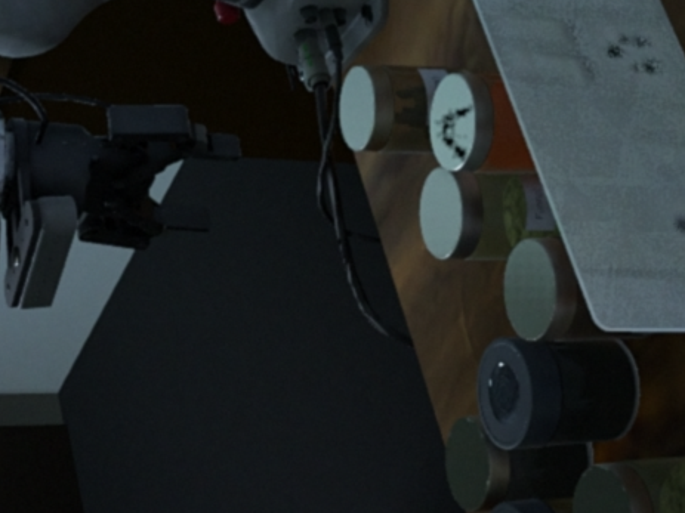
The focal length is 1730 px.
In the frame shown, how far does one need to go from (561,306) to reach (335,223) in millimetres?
538

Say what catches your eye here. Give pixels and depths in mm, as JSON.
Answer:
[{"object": "grey lidded dark jar", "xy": [614, 404], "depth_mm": 1220}]

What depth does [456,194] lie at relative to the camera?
1.27 meters

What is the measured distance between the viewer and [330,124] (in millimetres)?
1596

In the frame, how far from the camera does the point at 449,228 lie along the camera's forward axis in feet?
4.22

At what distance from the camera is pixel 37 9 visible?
4.791ft

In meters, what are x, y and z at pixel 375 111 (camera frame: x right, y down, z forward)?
(0.026, -0.117, 1.393)

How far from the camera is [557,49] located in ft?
2.88

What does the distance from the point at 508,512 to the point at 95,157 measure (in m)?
0.40

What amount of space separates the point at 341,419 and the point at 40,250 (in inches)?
78.06

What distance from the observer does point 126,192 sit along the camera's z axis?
4.387 feet

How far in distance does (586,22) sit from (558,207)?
5.41 inches

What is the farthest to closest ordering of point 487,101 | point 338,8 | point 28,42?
point 338,8 > point 28,42 > point 487,101

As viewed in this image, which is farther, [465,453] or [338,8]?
[338,8]

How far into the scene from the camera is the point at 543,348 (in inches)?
47.76

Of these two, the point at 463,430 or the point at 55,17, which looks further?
the point at 55,17

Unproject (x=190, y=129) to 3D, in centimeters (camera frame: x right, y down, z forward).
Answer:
(-11.4, -9.6, 130.1)

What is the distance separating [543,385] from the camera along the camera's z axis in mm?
1194
